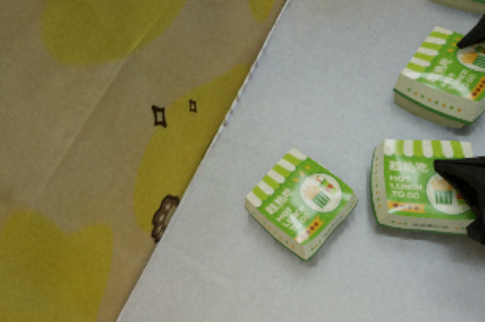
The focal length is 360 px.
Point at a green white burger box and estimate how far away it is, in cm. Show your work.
Pixel: (297, 215)
Opposite edges: (267, 173), (333, 231)
Size in pixels = sqrt((333 - 267)^2 + (231 - 173)^2) = 88 px
Physical size ≈ 11.4 cm
Distance from the camera = focal length * physical size / size in pixels = 360 * 11.4 / 88 = 46.6 cm
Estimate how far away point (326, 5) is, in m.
0.697
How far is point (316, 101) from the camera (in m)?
0.618
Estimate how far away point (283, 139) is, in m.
0.605
